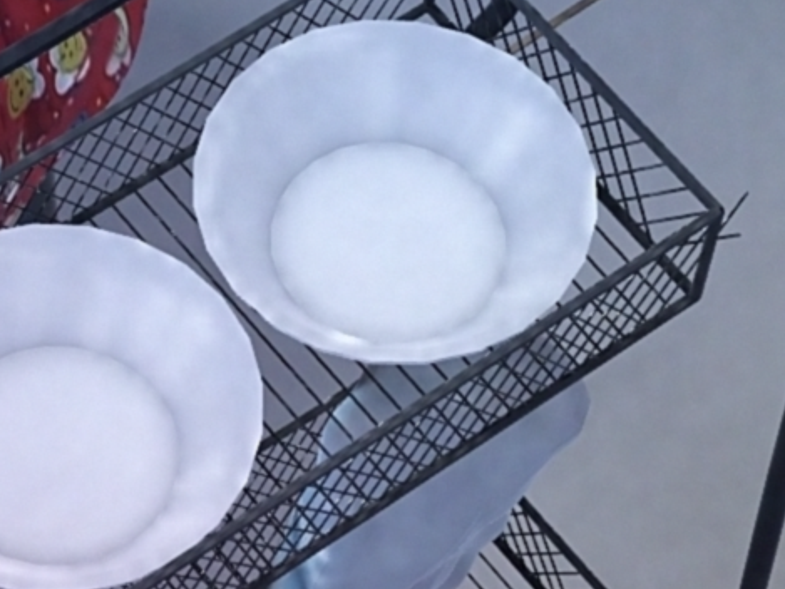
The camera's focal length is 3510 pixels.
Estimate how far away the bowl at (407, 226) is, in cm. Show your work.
Physical size ≈ 15.8 cm
Opposite edges: (194, 192), (595, 192)
Size in the image = 595 − 194 = 401 px
Depth = focal length × physical size ÷ size in the image = 3510 × 15.8 ÷ 401 = 138.3 cm
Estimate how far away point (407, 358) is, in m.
1.344
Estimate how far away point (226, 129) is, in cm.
139.2
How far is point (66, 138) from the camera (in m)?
1.363
